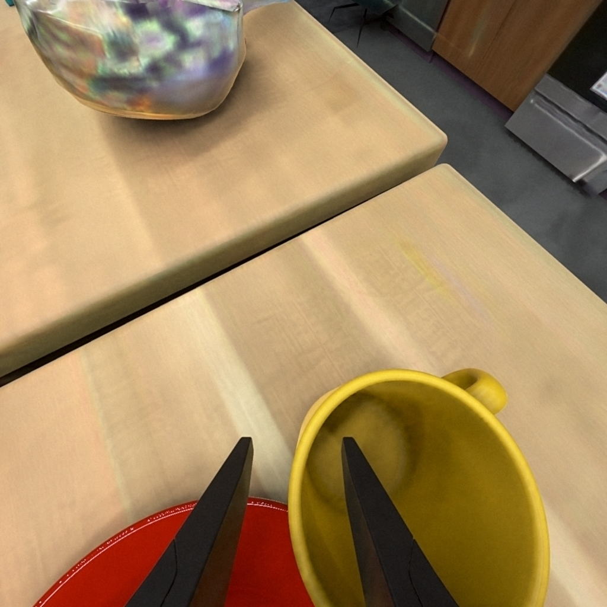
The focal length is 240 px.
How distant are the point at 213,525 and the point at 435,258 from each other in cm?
24.8

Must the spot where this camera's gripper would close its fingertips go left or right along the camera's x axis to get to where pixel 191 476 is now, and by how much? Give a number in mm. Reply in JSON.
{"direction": "left", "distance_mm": 74}

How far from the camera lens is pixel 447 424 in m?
0.119

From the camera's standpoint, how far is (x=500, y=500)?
0.096 meters

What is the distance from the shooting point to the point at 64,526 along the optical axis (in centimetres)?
15.6

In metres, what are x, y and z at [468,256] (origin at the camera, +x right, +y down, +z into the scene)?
(0.159, -0.045, 0.234)

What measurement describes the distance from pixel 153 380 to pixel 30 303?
0.136 meters

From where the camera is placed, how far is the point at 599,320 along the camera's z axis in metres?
0.213

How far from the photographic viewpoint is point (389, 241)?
238mm

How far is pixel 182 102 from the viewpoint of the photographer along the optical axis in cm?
24.6

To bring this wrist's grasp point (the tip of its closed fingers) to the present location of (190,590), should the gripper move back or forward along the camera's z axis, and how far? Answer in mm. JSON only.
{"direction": "back", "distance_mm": 44}

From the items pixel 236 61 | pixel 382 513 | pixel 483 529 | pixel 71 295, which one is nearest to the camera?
pixel 382 513

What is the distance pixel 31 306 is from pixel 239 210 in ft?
0.654

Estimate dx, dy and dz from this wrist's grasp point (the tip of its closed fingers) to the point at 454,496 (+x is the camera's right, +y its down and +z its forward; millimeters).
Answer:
(77, 39, 23)

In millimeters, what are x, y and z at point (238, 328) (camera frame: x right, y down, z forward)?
(-55, 21, 204)

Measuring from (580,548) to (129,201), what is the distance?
45.6cm

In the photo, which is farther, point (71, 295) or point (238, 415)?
point (71, 295)

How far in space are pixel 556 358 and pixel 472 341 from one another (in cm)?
6.8

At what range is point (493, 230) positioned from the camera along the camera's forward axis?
0.245 meters

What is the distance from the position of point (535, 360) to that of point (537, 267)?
0.305 feet

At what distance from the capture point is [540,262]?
0.233m

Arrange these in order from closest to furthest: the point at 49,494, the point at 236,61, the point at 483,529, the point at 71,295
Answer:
the point at 483,529 < the point at 49,494 < the point at 71,295 < the point at 236,61

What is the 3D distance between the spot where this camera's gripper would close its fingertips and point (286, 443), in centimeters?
9.0

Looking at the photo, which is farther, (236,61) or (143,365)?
(236,61)

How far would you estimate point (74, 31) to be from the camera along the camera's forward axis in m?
0.169

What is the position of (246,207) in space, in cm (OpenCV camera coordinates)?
(-5.9, -10.0, 25.2)

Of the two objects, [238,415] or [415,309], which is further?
[415,309]
